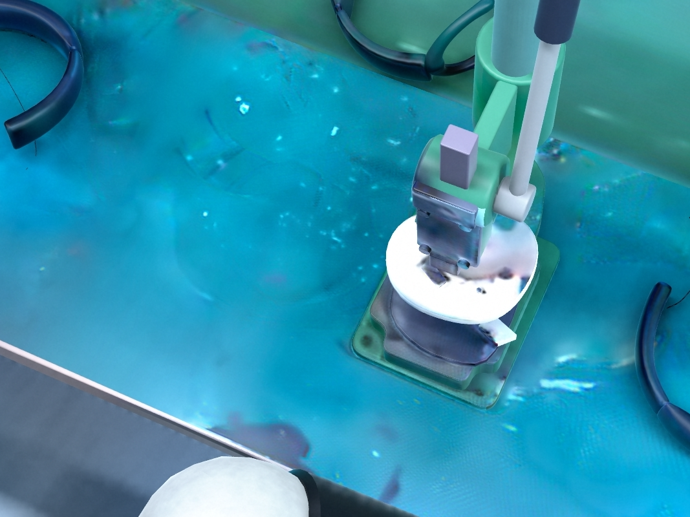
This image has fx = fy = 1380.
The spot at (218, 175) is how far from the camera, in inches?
46.1

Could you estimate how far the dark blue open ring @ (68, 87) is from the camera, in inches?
46.1

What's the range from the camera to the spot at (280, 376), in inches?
43.2

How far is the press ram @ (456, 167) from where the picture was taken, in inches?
34.0

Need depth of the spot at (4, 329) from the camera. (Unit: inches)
44.4

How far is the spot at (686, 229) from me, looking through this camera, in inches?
44.4

